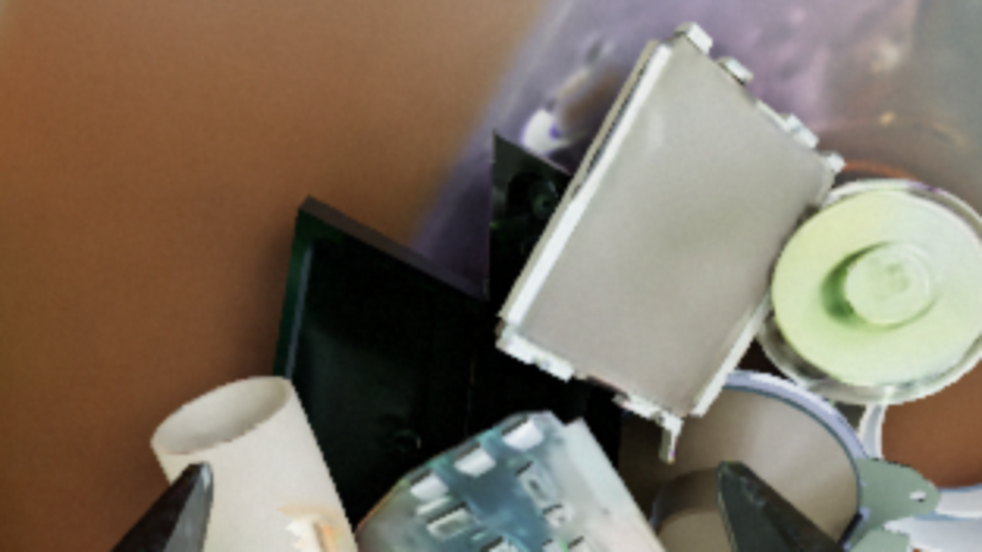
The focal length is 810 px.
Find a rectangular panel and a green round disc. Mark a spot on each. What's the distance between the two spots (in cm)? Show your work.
Rectangular panel: at (688, 211), depth: about 17.7 cm
Green round disc: at (908, 330), depth: about 18.0 cm
Offset across the image: about 5.6 cm
Depth offset = 18.0 - 17.7 = 0.3 cm
Straight-line distance = sqrt(offset across the image^2 + depth offset^2) = sqrt(5.6^2 + 0.3^2) = 5.6 cm
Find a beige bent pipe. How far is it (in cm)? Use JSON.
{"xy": [302, 525], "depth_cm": 17.0}
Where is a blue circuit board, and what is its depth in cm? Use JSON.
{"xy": [516, 544], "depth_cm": 19.5}
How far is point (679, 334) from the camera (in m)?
0.189
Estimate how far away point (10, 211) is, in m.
0.207
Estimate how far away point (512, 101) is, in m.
0.190
